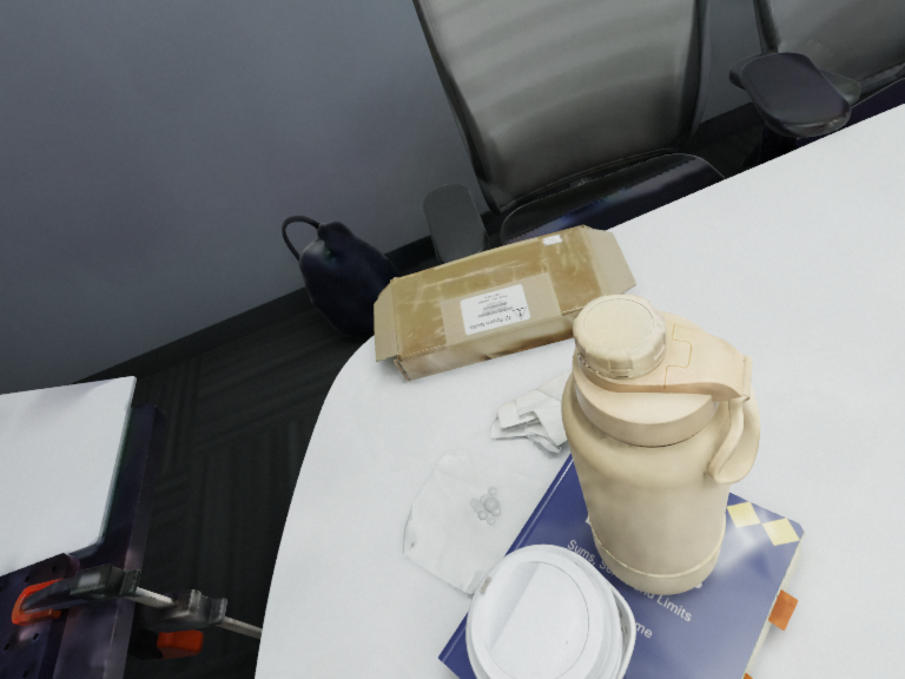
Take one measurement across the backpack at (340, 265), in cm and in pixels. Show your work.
Physical size ≈ 23.6 cm
Edges: (310, 296), (365, 241)
Size in pixels = sqrt((365 - 310)^2 + (296 - 241)^2) = 78 px
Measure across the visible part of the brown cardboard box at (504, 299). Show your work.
Physical size ≈ 31.3 cm
Edges: (374, 334), (629, 267)
Size in pixels = sqrt((629 - 374)^2 + (334 - 267)^2) = 264 px
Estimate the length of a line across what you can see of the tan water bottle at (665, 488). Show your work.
Physical size ≈ 8.1 cm
Edges: (578, 479), (728, 496)
Size in pixels = sqrt((728 - 578)^2 + (496 - 479)^2) = 151 px
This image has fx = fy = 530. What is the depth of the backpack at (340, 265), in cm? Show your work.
Distance = focal length * physical size / size in pixels = 530 * 23.6 / 78 = 160.4 cm
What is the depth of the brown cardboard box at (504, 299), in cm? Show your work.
Distance = focal length * physical size / size in pixels = 530 * 31.3 / 264 = 62.8 cm
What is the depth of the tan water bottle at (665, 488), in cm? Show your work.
Distance = focal length * physical size / size in pixels = 530 * 8.1 / 151 = 28.4 cm
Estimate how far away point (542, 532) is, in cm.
44.8
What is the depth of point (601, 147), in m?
1.150
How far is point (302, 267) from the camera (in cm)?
149.0
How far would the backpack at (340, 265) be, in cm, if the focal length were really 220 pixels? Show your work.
Distance = focal length * physical size / size in pixels = 220 * 23.6 / 78 = 66.6 cm
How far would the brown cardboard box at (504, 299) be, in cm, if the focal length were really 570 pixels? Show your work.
Distance = focal length * physical size / size in pixels = 570 * 31.3 / 264 = 67.6 cm
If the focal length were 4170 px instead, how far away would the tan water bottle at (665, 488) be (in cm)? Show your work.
Distance = focal length * physical size / size in pixels = 4170 * 8.1 / 151 = 223.7 cm
